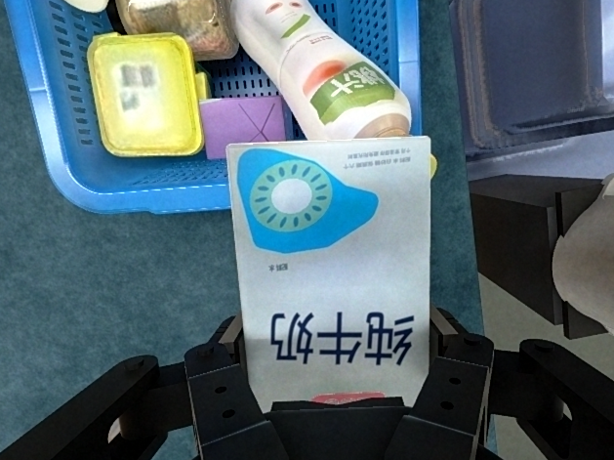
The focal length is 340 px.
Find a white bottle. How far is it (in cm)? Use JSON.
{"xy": [360, 98], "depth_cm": 19.5}
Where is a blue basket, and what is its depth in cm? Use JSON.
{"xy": [109, 178], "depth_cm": 26.6}
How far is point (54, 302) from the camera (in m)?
0.37
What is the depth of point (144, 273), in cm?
36.9
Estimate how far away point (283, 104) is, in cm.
27.7
